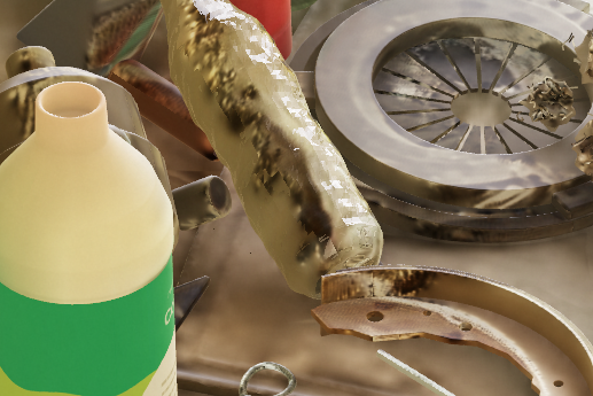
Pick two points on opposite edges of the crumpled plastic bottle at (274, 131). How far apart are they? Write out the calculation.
Physical span ≈ 5.8 cm
Edges: (221, 161), (309, 112)
Span in the image = √((309 − 221)² + (161 − 112)²) = 101 px
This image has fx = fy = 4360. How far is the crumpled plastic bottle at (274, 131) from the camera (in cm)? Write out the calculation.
Depth = focal length × physical span / span in the image = 4360 × 5.8 / 101 = 250.4 cm
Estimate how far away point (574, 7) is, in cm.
263.1
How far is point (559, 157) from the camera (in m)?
2.509
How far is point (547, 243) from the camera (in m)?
2.484
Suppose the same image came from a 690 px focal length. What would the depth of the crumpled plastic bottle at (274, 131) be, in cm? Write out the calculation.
Depth = focal length × physical span / span in the image = 690 × 5.8 / 101 = 39.6 cm
